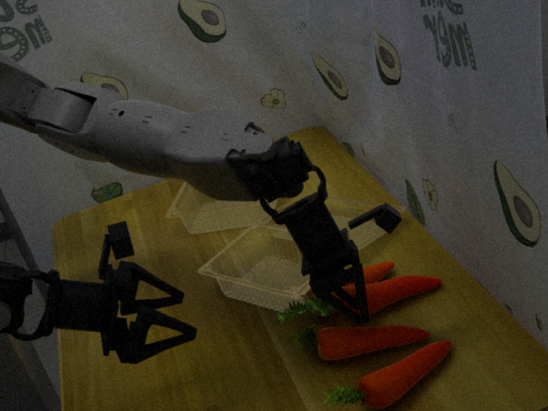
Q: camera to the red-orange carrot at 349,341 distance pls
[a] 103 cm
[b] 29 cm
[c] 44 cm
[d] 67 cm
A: a
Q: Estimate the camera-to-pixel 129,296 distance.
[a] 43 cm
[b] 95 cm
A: b
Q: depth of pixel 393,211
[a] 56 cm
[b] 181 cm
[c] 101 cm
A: c
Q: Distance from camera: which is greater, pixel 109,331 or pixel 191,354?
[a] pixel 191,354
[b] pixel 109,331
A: a
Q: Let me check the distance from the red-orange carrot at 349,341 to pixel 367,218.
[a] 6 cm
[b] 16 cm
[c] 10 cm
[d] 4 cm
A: b
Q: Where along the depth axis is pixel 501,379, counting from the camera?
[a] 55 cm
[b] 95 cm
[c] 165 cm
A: b
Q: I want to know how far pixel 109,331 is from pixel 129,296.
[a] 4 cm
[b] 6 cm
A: b
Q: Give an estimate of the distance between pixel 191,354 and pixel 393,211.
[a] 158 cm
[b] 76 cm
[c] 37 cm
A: c
